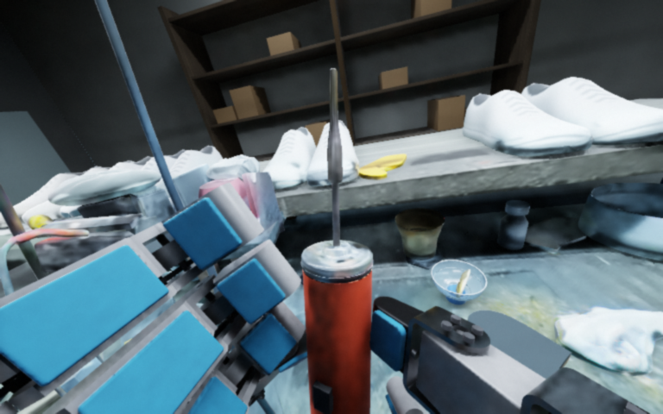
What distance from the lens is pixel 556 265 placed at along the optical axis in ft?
1.245

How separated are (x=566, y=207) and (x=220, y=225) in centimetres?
75.7

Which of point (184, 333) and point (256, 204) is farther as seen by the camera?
point (256, 204)

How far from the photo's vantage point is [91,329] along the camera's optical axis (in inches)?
2.40

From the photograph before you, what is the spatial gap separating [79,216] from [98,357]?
20.1 centimetres

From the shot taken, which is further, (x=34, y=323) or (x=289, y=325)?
(x=289, y=325)

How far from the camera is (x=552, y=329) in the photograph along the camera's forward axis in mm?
290

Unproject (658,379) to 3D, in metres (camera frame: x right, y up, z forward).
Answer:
(0.349, -0.184, 0.228)

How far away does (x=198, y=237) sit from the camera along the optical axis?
0.080 m

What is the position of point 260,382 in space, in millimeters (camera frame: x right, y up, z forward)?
(-52, -128, 156)

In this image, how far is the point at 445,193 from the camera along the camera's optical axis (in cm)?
33.8

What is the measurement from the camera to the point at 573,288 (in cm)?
33.5

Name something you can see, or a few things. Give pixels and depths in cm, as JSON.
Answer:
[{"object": "white crumpled rag", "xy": [629, 331], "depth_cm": 26.3}]

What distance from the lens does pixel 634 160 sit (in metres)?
0.292

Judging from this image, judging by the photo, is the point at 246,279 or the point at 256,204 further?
the point at 256,204

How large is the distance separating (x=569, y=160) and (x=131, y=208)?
57.8 cm

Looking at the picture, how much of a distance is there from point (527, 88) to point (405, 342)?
633mm

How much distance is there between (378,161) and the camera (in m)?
0.429
